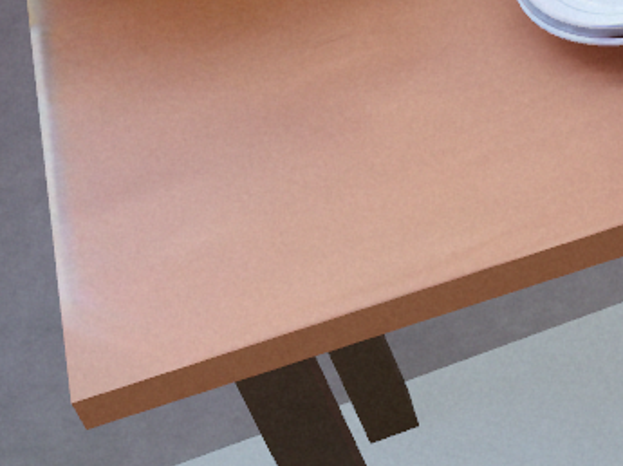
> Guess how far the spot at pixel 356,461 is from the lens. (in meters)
1.94
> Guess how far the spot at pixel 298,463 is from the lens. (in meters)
1.92
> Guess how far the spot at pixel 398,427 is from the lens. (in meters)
2.66
